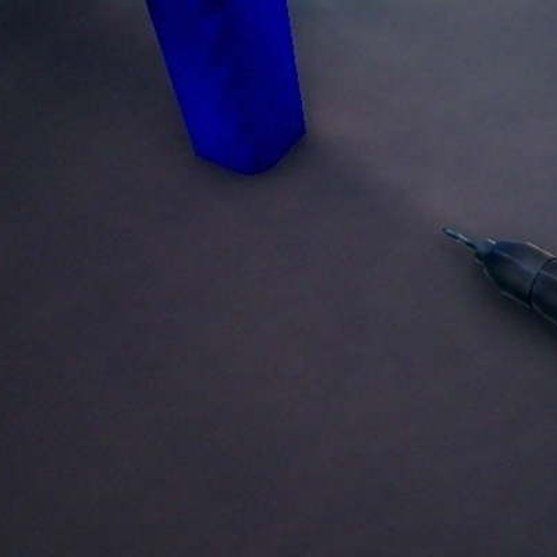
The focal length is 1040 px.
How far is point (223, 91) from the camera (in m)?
0.534
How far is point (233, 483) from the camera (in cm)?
45.1
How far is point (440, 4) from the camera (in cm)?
65.8
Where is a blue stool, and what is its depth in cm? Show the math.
Position in the image: (254, 96)
Opposite edges: (174, 91), (297, 73)
Span in pixels = √((297 − 174)² + (91 − 73)²) = 124 px
Physical span ≈ 6.7 cm
Depth = focal length × physical span / span in pixels = 1040 × 6.7 / 124 = 56.2 cm
